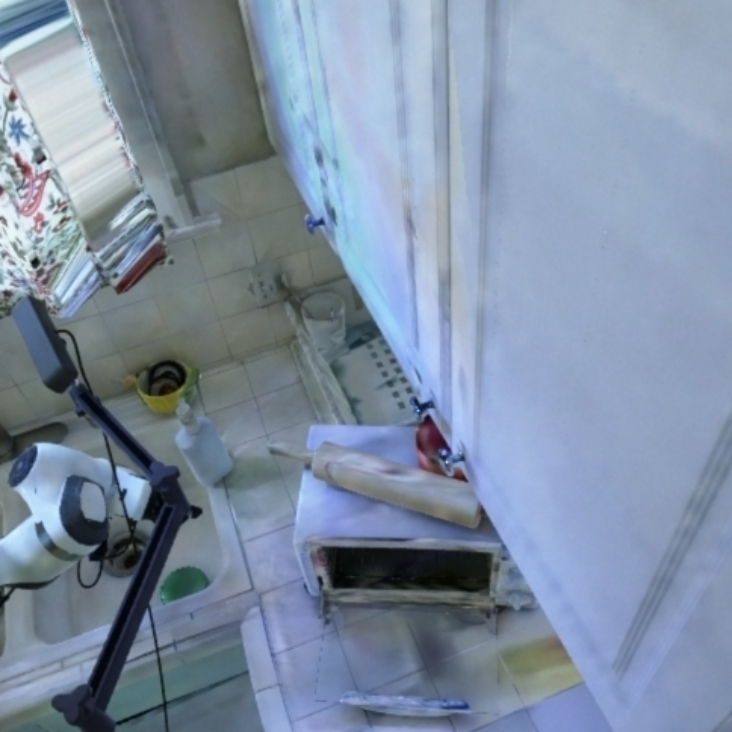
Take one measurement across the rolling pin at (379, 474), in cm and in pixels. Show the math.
True span ≈ 6.1 cm
Endpoints: (373, 497), (385, 458)
Span in the image = √((385 − 373)² + (497 − 458)²) = 41 px
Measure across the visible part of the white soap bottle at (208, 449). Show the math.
True span ≈ 7.3 cm
Endpoints: (187, 461), (222, 442)
Span in the image = √((222 − 187)² + (461 − 442)²) = 40 px
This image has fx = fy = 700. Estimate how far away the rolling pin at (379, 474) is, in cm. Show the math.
Distance from the camera = focal length × true span ÷ span in the image = 700 × 6.1 ÷ 41 = 104.1 cm
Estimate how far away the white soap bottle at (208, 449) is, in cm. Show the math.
Distance from the camera = focal length × true span ÷ span in the image = 700 × 7.3 ÷ 40 = 127.8 cm
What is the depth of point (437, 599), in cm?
113.4
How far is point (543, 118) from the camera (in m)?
0.357
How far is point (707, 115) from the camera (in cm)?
25.2
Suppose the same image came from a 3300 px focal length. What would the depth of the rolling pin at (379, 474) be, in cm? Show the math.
Distance from the camera = focal length × true span ÷ span in the image = 3300 × 6.1 ÷ 41 = 491.0 cm
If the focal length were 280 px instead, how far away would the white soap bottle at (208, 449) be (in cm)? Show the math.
Distance from the camera = focal length × true span ÷ span in the image = 280 × 7.3 ÷ 40 = 51.1 cm
